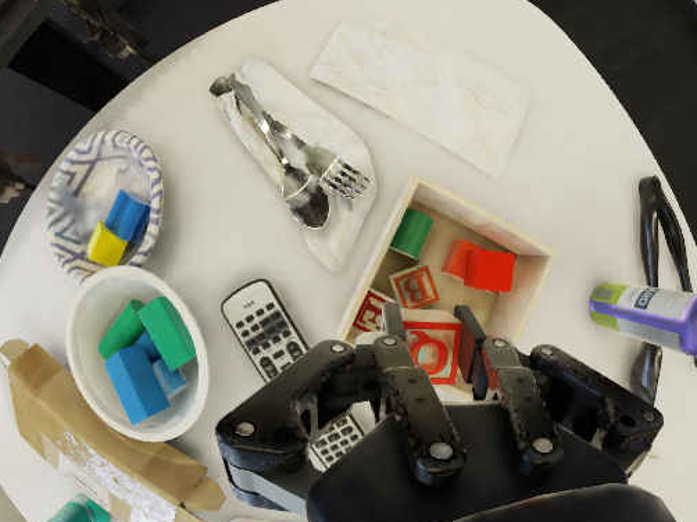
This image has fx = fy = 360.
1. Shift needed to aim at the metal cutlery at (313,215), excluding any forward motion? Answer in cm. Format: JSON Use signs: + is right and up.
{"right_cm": -7.2, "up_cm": 2.8}
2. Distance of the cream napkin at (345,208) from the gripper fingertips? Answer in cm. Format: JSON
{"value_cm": 16.0}
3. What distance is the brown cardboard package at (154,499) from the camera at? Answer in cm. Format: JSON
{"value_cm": 25.4}
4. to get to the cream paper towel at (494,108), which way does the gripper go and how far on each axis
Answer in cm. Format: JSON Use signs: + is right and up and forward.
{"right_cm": 9.6, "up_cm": 12.9, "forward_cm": 18.6}
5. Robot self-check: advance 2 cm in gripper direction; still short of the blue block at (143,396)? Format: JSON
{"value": true}
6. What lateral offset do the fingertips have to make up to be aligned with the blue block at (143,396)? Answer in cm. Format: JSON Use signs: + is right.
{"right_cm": -21.0}
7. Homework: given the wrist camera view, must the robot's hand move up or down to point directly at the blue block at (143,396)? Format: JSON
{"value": "down"}
